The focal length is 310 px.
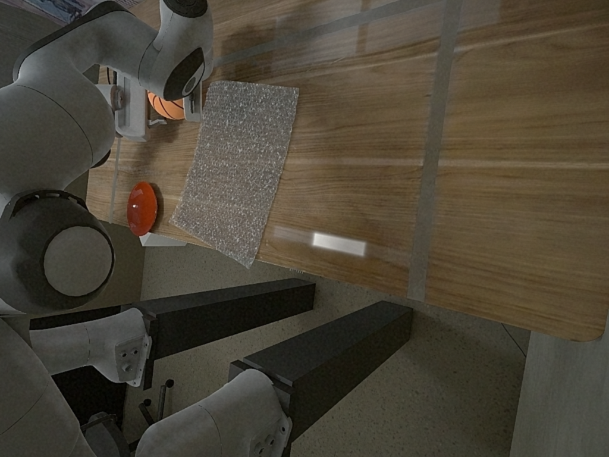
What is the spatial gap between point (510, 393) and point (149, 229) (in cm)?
135.8

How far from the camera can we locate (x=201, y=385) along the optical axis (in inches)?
83.00

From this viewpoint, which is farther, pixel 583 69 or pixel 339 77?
pixel 339 77

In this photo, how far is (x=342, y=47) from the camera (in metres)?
0.592

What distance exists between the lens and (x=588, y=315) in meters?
0.382

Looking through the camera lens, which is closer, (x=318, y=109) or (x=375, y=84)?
(x=375, y=84)

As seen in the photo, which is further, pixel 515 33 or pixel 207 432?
pixel 207 432

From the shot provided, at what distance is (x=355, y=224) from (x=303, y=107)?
268 millimetres

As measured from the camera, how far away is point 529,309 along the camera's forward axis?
0.415m

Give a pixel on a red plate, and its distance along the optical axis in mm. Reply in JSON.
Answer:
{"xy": [147, 215], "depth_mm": 950}

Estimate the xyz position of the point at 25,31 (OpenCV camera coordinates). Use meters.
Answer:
(-1.684, -1.188, 1.894)

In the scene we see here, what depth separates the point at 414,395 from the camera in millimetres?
1330

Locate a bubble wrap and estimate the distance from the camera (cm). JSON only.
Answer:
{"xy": [223, 213], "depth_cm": 75.6}

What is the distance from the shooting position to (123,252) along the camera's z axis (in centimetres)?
243.2

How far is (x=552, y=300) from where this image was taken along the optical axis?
402mm

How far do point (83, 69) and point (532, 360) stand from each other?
4.254ft

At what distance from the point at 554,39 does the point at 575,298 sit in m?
0.335

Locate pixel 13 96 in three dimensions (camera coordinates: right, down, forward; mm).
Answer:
(-293, -133, 315)

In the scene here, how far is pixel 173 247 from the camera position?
7.724 ft
